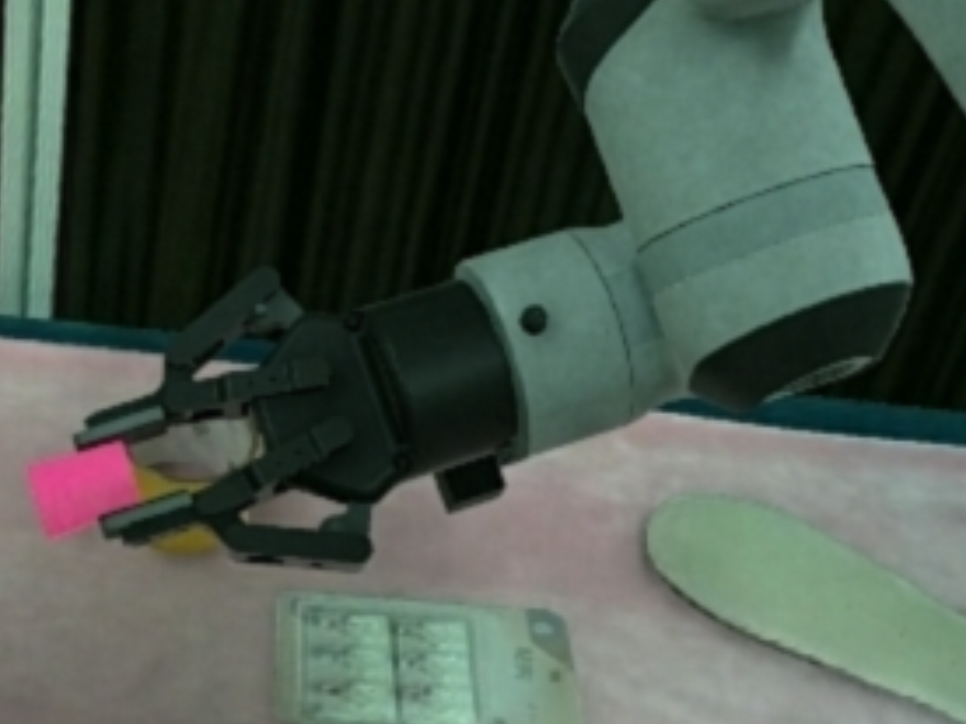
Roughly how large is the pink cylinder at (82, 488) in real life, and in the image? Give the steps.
Physical size ≈ 4.0 cm
Opposite edges: (35, 504), (132, 472)
Size in pixels = √((132 − 35)² + (504 − 472)²) = 102 px
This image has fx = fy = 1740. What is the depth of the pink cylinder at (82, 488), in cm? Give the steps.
Depth = focal length × physical size ÷ size in pixels = 1740 × 4.0 ÷ 102 = 68.2 cm
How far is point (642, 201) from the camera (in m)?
0.651
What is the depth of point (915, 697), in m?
1.018
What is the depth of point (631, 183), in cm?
65.4
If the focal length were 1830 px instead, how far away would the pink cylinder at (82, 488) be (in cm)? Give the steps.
Depth = focal length × physical size ÷ size in pixels = 1830 × 4.0 ÷ 102 = 71.8 cm
